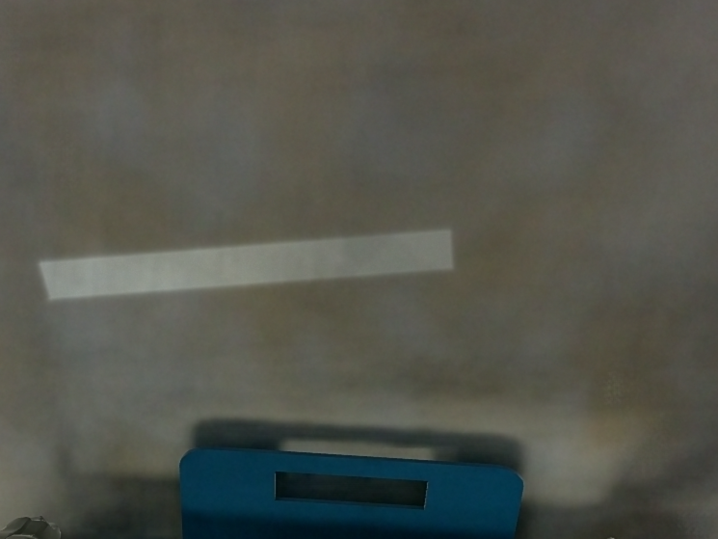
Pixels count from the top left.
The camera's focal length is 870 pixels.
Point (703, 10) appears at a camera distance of 0.107 meters.
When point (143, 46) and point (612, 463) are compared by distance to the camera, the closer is point (143, 46).
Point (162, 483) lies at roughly 0.145 meters from the camera.
